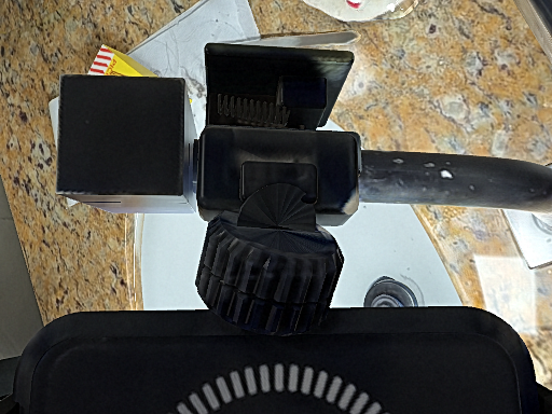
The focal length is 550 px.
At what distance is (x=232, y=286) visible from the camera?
3.44 inches

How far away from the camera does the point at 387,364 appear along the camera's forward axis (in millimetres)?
94

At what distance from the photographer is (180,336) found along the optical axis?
9.4 centimetres

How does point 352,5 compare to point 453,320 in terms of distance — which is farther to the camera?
point 352,5

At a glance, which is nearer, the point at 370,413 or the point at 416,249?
the point at 370,413

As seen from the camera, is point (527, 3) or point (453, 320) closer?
point (453, 320)

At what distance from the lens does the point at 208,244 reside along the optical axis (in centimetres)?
9.0

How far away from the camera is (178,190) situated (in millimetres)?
114

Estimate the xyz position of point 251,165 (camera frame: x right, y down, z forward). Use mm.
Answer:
(-4, -7, 96)

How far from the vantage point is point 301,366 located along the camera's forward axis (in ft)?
0.307

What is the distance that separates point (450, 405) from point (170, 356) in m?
0.048

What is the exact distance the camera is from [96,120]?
11.4cm

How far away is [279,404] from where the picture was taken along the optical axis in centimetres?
9.2

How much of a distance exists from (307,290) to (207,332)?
0.067 ft

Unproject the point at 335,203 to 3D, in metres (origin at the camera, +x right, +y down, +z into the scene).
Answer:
(0.011, -0.001, 0.098)

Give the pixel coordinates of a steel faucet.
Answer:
(116, 171)

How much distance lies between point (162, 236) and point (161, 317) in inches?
15.03

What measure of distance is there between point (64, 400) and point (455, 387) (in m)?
0.066
